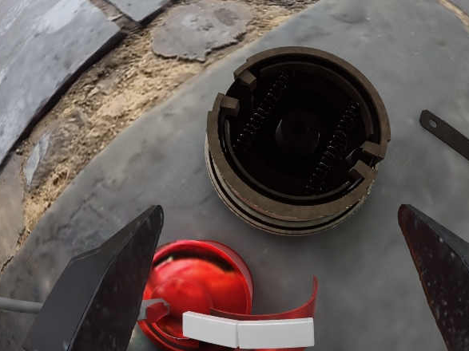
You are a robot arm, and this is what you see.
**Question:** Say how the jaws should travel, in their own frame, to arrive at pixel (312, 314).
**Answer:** right by 26 mm, then down by 107 mm, then forward by 22 mm

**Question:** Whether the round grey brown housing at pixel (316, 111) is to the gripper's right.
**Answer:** yep

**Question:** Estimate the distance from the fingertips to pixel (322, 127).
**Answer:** 134 mm

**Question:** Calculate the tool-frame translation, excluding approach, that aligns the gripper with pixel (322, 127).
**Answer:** right by 40 mm, then down by 16 mm

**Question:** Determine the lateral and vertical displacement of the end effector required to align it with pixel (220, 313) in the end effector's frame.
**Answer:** left by 32 mm, then down by 86 mm

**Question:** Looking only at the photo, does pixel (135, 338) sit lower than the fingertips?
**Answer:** yep

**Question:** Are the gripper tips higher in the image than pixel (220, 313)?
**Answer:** yep

